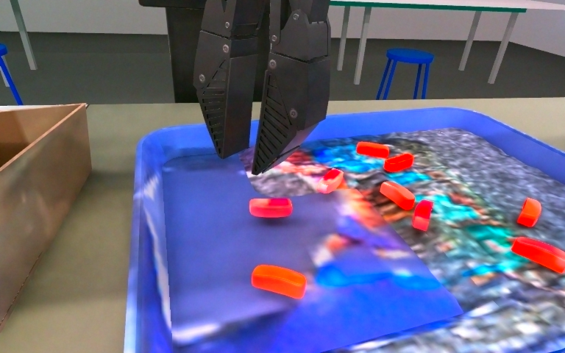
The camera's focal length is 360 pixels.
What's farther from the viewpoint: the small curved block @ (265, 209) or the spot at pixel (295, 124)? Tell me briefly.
The farther one is the small curved block @ (265, 209).

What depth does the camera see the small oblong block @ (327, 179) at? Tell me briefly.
That's 12 in.

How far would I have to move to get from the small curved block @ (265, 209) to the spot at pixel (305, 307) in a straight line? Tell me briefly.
They're about 3 in apart.

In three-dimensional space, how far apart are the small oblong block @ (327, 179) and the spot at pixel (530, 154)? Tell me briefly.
It's about 9 in.

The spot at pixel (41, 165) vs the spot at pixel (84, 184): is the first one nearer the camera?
Yes.

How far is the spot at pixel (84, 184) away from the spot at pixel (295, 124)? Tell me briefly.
Roughly 9 in.

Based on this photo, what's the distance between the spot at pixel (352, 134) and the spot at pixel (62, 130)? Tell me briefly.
~11 in

